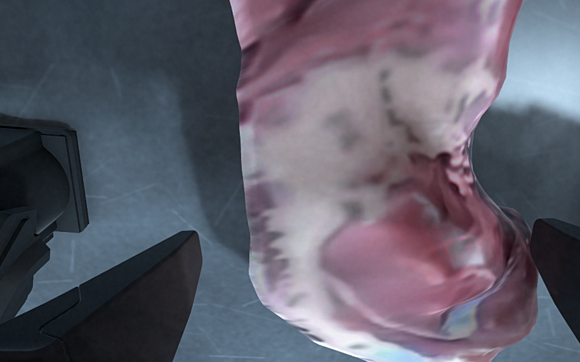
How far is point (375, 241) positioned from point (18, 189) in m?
0.176

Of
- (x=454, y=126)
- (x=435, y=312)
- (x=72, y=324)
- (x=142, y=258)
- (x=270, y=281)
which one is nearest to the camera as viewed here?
(x=72, y=324)

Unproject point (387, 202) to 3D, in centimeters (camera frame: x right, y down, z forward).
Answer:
(2.9, 0.6, 12.3)

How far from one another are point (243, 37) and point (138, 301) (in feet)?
0.334

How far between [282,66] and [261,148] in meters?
0.038

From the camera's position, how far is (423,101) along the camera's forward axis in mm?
120

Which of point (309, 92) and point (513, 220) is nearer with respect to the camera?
point (309, 92)

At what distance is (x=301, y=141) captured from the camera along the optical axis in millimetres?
145

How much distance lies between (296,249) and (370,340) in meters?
0.060

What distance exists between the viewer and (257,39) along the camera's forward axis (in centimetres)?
14.3

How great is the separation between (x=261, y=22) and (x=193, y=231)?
74mm

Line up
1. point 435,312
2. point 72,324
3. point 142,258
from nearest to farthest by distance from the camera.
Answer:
1. point 72,324
2. point 142,258
3. point 435,312

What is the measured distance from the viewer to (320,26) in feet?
0.416

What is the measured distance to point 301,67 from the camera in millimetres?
128

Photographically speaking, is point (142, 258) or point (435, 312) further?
point (435, 312)

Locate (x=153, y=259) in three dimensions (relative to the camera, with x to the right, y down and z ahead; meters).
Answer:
(-0.029, 0.017, 0.090)

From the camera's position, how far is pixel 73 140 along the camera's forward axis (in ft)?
0.781

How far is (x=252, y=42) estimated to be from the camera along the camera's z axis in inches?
5.76

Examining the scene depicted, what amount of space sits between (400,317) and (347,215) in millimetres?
54

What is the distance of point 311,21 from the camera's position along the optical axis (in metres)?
0.130

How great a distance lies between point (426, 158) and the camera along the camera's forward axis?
12.3 centimetres

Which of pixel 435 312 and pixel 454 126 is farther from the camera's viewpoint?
pixel 435 312

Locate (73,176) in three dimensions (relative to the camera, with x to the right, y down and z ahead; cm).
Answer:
(-12.5, -0.3, 24.5)
